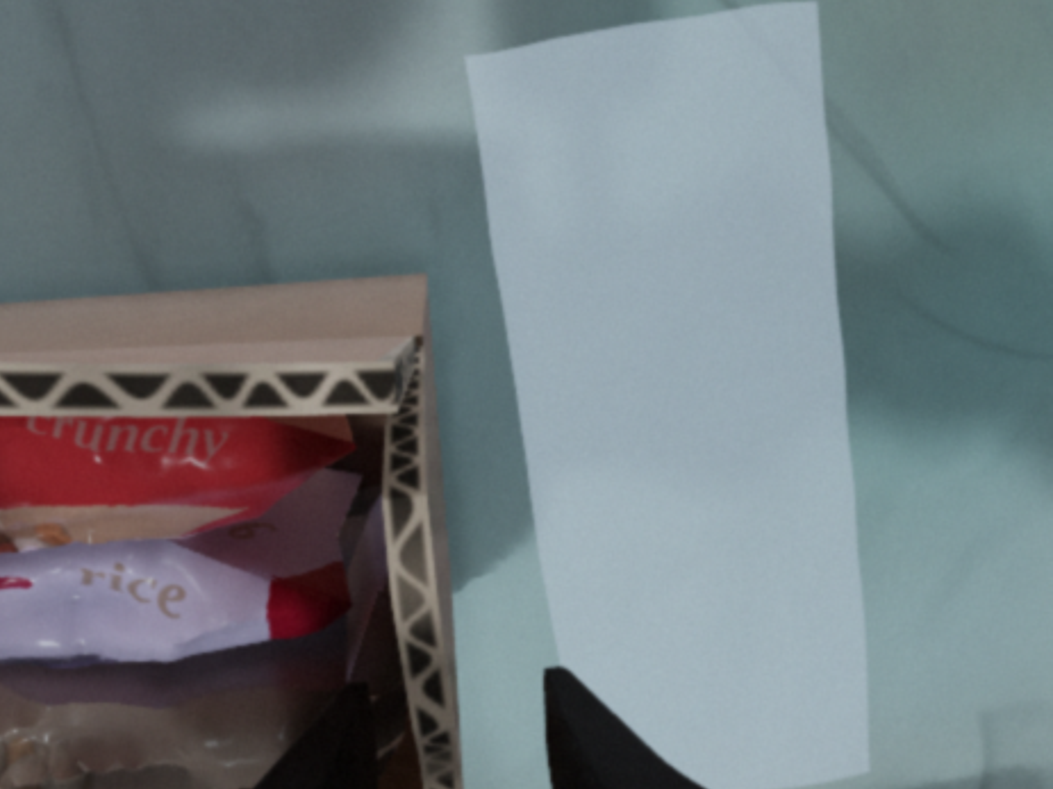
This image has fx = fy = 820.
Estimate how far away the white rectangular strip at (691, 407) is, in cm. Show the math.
Real span ≈ 10.4 cm
Endpoints: (523, 432), (845, 386)
Span in pixels = √((845 − 523)² + (432 − 386)²) = 325 px
Depth = focal length × real span ÷ span in pixels = 820 × 10.4 ÷ 325 = 26.2 cm
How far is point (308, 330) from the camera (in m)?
0.124
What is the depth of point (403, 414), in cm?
7.9
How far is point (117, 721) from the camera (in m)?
0.155
